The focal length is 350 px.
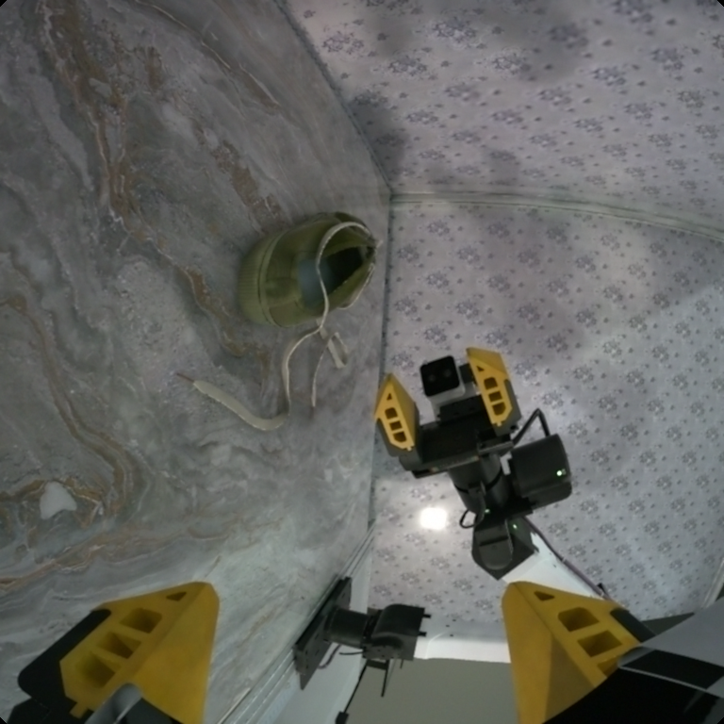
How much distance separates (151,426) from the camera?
0.174 metres

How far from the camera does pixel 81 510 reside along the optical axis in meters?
0.124

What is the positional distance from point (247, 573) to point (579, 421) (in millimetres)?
664

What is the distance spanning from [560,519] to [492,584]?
22.3 centimetres

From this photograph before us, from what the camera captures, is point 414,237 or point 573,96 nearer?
point 573,96

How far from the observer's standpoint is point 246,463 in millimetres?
269

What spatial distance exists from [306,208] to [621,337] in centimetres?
66.3

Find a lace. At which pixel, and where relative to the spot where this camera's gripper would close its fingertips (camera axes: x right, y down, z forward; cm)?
(244, 412), offset (-9.1, -3.6, 16.6)

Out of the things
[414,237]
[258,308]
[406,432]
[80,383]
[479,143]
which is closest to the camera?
[80,383]

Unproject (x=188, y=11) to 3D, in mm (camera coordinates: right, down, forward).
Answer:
(-116, -234, 127)

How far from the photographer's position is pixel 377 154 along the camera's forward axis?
55.8cm

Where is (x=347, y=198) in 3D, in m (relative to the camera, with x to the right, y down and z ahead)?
(-0.020, -0.222, 0.438)

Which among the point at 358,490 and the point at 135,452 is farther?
the point at 358,490

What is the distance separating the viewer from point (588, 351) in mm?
616

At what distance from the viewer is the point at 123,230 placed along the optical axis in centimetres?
14.2

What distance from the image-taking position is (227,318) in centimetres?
23.7

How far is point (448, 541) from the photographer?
2.312ft

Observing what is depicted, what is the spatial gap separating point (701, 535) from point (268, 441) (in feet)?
3.386
